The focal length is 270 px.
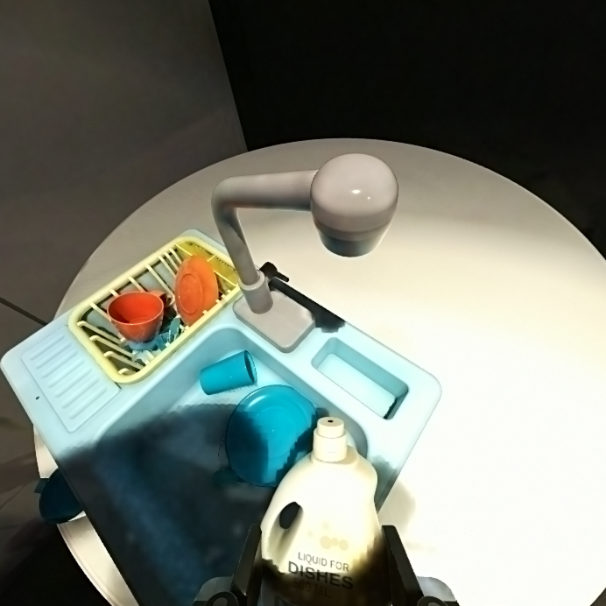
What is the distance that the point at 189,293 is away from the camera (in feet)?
1.146

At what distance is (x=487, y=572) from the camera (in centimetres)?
23.2

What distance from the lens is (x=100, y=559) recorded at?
272mm

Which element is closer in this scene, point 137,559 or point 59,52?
point 137,559

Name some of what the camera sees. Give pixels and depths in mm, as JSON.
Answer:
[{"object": "grey toy faucet", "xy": [352, 200], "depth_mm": 93}, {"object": "orange cup", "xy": [142, 319], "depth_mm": 371}, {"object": "turquoise cup", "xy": [222, 376], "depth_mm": 291}, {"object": "yellow dish rack", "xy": [222, 273], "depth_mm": 382}, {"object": "bottle", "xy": [319, 574], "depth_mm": 109}]

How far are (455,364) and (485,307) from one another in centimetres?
11.1

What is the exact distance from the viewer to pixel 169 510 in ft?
0.819

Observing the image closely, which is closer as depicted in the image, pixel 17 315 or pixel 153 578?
pixel 153 578

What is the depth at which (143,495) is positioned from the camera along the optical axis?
0.244 m

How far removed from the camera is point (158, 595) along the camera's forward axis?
0.178 m

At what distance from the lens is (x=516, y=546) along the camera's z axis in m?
0.239

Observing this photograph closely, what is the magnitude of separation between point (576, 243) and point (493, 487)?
0.430 m

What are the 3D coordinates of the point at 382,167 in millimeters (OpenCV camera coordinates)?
(29, -48, 97)

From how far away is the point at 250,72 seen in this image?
1.137 metres

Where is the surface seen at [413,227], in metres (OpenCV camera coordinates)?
(0.210, -0.140, 0.498)

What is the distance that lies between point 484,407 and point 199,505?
1.089 ft

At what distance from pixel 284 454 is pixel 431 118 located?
100.9 centimetres

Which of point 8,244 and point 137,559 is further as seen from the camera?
point 8,244
